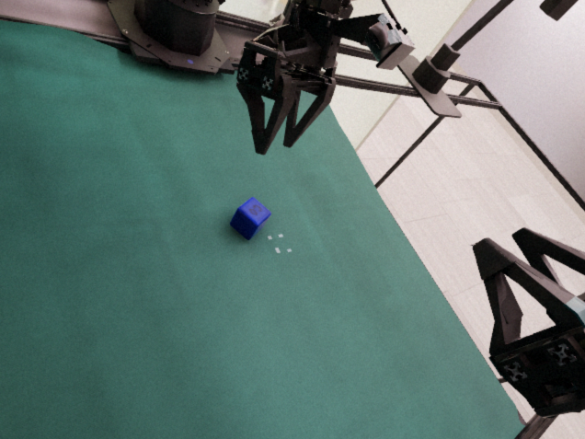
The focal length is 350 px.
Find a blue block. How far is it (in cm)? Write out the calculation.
Position in the image: (243, 220)
Edge pixels: (238, 231), (261, 204)
Apparent size = √((261 - 238)² + (231 - 204)²) = 35 px
Actual size ≈ 5.3 cm
Depth = focal length · actual size / apparent size = 350 · 5.3 / 35 = 53.0 cm
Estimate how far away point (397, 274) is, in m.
0.641
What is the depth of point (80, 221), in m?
0.421
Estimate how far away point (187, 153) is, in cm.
55.5
